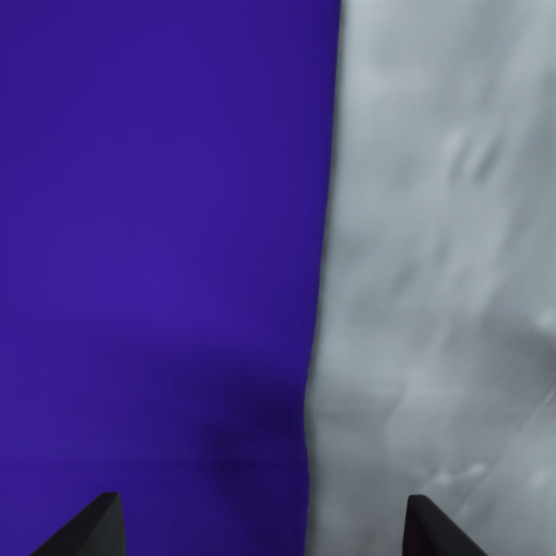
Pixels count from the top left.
measured depth of the surface at 354,321 = 13.3 cm
measured depth of the surface at 312,57 = 10.6 cm
measured depth of the surface at 197,441 = 13.8 cm
measured depth of the surface at 544,531 = 15.6 cm
measured depth of the surface at 4,43 = 10.5 cm
measured depth of the surface at 7,495 = 14.4 cm
